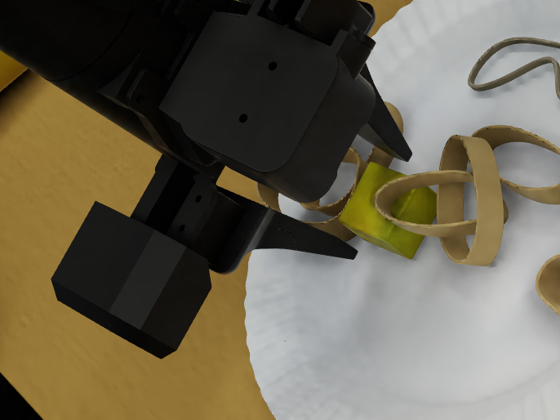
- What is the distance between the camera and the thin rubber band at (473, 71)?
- 789 mm
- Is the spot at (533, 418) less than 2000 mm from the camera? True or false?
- true
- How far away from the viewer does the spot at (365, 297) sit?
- 779 mm
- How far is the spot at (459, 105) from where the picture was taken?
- 792 mm
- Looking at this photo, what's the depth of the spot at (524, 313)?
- 718 mm
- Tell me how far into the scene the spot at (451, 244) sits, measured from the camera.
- 749 mm
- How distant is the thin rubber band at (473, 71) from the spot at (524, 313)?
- 117 mm
